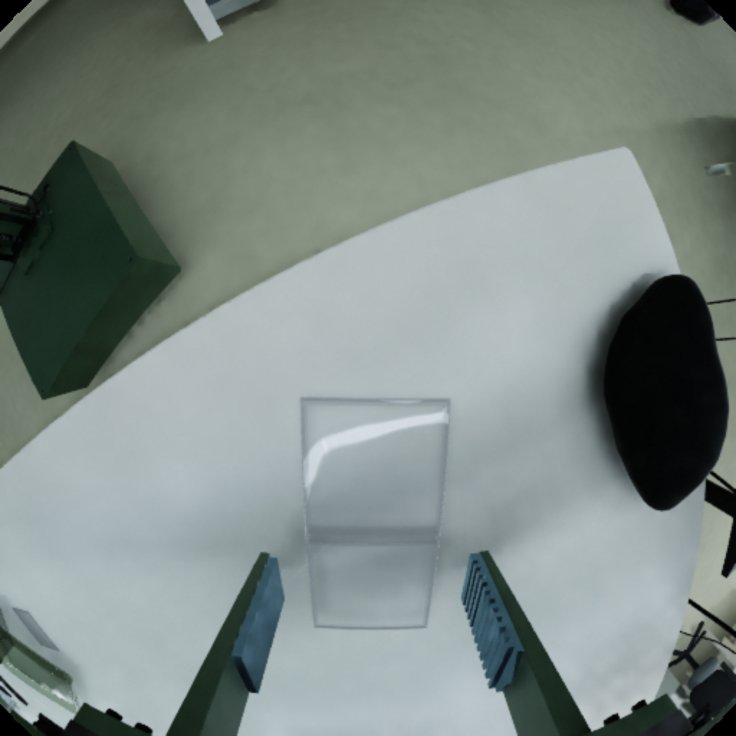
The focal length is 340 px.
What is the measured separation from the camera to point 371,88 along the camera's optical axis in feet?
2.500

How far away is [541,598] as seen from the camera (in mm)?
129

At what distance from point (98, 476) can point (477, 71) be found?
124.9 cm

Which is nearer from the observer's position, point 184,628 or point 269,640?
point 269,640

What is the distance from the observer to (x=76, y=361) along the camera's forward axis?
0.661 meters

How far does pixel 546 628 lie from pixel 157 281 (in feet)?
3.022

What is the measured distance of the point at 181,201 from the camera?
805 millimetres

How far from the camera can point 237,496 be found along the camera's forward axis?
0.395 feet

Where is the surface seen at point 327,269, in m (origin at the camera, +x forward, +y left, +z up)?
(0.109, 0.013, 0.032)

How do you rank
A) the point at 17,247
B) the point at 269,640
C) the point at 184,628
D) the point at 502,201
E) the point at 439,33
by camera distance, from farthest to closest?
1. the point at 439,33
2. the point at 17,247
3. the point at 184,628
4. the point at 502,201
5. the point at 269,640

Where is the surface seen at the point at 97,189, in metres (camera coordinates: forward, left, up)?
(0.558, 0.645, 0.426)

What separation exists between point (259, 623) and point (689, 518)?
0.750 ft

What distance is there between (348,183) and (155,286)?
0.560m

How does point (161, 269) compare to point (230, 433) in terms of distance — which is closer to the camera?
point (230, 433)

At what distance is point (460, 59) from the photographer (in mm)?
741

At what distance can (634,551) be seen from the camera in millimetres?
127

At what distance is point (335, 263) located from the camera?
0.109m
